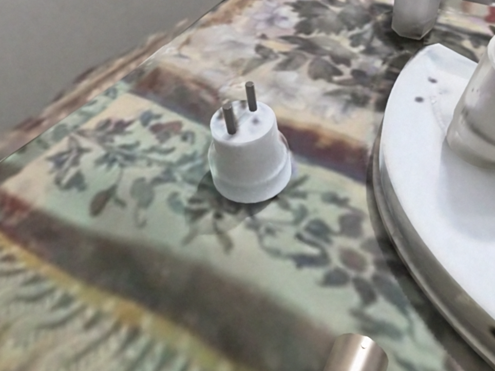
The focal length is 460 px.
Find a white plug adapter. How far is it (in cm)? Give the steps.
Pixel: (239, 164)
Endpoints: (209, 162), (278, 130)
Size in pixels = sqrt((278 - 209)**2 + (162 - 130)**2) = 76 px
Physical size ~ 4.0 cm
Distance from the camera = focal length * physical size / size in pixels = 460 * 4.0 / 76 = 24.2 cm
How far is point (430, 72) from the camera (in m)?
0.269
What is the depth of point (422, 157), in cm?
22.3
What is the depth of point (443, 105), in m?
0.248
